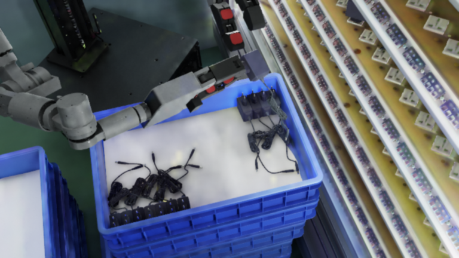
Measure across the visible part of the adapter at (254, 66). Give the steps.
Actual span ≈ 8.7 cm
Endpoints: (247, 53), (263, 82)
Span in the image = √((263 - 247)² + (82 - 53)²) = 33 px
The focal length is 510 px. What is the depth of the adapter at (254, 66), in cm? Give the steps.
Depth = focal length · actual span / span in the image = 510 · 8.7 / 33 = 134.5 cm
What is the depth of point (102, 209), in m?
1.41
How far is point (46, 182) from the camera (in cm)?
165.5
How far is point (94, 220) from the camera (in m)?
2.04
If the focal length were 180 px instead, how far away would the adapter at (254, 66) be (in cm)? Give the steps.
Depth = focal length · actual span / span in the image = 180 · 8.7 / 33 = 47.5 cm
